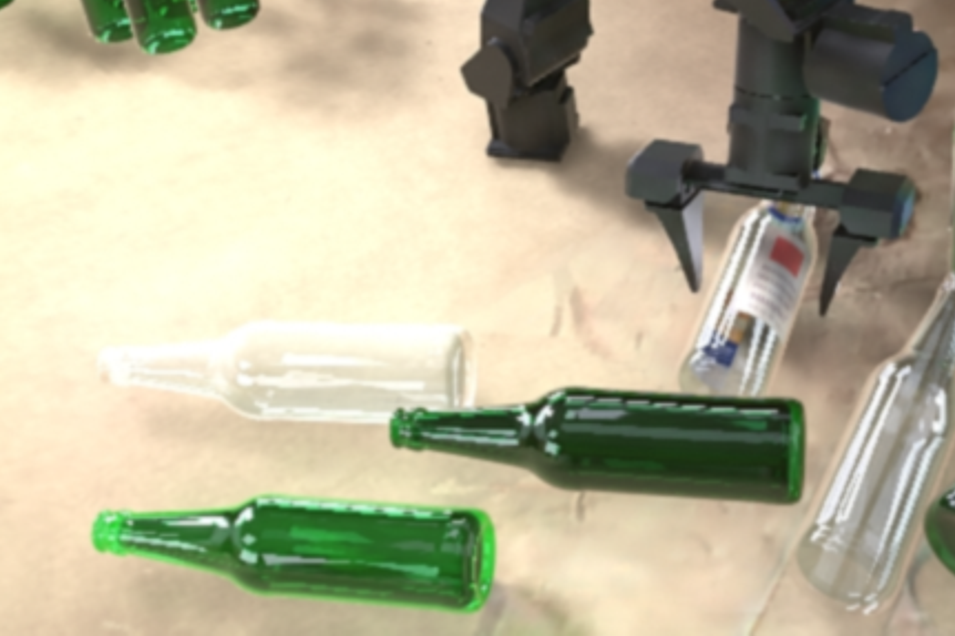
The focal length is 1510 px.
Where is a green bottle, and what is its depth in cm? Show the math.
Pixel: (298, 546)
Endpoints: (91, 534), (495, 562)
Size in the image = √((495 - 91)² + (562 - 534)²) = 405 px
Physical size ≈ 25.3 cm
Depth = focal length × physical size / size in the image = 1510 × 25.3 / 405 = 94.3 cm
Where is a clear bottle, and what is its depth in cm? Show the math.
Pixel: (894, 433)
Endpoints: (849, 422), (948, 460)
Size in the image = √((948 - 849)² + (460 - 422)²) = 106 px
Physical size ≈ 6.1 cm
Depth = focal length × physical size / size in the image = 1510 × 6.1 / 106 = 86.9 cm
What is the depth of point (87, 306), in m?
1.18
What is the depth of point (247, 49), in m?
1.46
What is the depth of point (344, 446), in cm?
102.6
